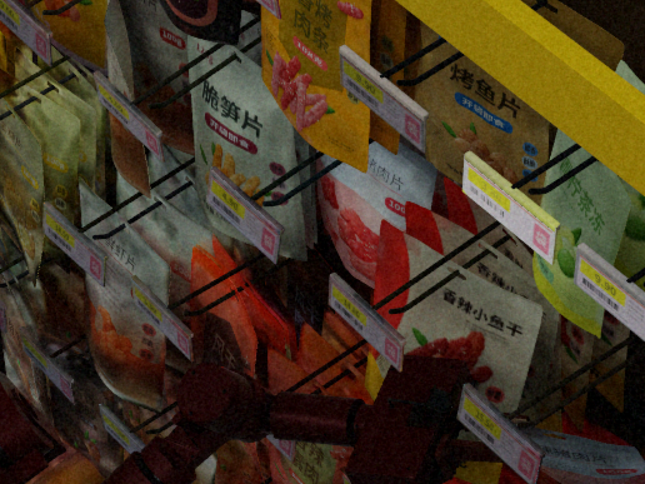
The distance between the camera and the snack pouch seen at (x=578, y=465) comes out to 8 feet.
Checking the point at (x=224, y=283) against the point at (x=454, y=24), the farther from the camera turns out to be the point at (x=224, y=283).
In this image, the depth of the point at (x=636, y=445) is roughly 9 feet.
